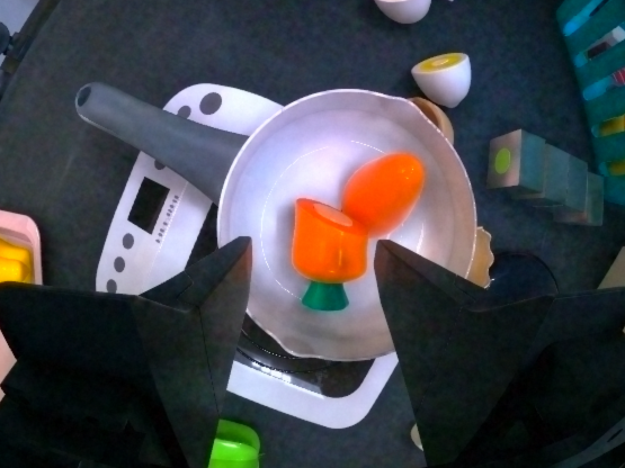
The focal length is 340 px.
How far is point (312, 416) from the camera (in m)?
0.174
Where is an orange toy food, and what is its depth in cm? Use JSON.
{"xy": [324, 248], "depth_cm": 13.3}
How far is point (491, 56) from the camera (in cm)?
19.9
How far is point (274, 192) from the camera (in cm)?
16.5
